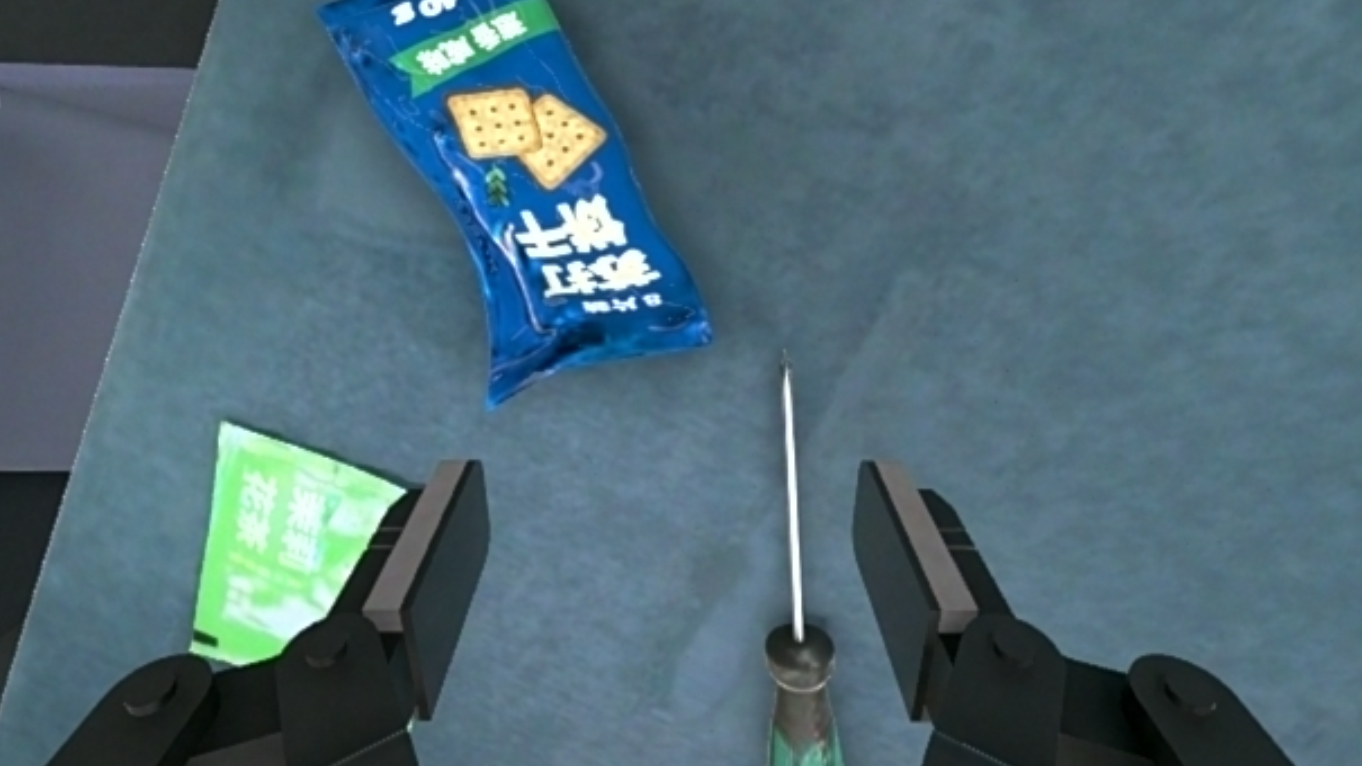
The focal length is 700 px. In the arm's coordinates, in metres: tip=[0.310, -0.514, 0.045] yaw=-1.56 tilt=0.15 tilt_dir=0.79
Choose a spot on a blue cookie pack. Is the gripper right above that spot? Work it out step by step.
Blue cookie pack: pixel (482, 122)
Going straight down, the gripper lands at: (700, 346)
Offset right in the picture ≈ -0.052 m
Offset up in the picture ≈ 0.068 m
Picture right, in the arm's axes = (cos(yaw), sin(yaw)) = (cos(-1.56), sin(-1.56)) = (0.011, -1.000)
Picture up, in the arm's axes = (-sin(yaw), cos(yaw)) = (1.000, 0.011)
Move = offset right × picture right + offset up × picture up = -0.052 × (0.011, -1.000) + 0.068 × (1.000, 0.011) = (0.067, 0.053) m
New position = tip + move = (0.310, -0.514) + (0.067, 0.053) = (0.377, -0.461) m
Distance to move = √(0.067² + 0.053²) = 0.085 m
Lined up (within 0.02 m)? 0.085 ≥ 0.02, so no
